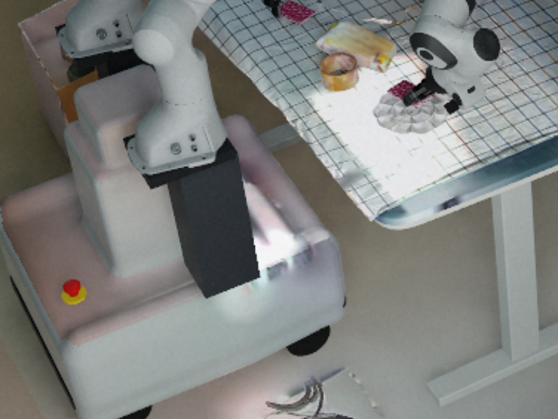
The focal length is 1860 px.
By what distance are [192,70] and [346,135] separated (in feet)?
1.285

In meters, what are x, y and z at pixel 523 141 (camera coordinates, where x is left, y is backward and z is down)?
(-0.527, -4.014, -0.146)

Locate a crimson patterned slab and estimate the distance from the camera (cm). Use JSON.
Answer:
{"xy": [294, 15], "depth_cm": 446.1}

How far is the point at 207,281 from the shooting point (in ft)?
14.119

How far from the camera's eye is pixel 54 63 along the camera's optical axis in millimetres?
5338

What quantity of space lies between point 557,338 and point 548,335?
0.024m

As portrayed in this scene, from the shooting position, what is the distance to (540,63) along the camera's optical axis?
4213 mm

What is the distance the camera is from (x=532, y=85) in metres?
4.157

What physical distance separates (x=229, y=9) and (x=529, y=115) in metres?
0.855

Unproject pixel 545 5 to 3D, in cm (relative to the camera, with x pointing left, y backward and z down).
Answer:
(-62.8, -437.8, -48.1)

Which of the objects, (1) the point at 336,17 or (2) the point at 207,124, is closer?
(2) the point at 207,124

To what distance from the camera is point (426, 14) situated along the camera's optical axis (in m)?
3.812

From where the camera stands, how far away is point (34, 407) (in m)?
4.648

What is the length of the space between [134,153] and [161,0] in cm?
39.8

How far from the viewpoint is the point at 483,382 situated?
448.7 cm

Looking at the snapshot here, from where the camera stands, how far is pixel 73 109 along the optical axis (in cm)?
505.3

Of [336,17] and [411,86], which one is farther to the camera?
[336,17]

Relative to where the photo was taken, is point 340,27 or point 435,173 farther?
point 340,27
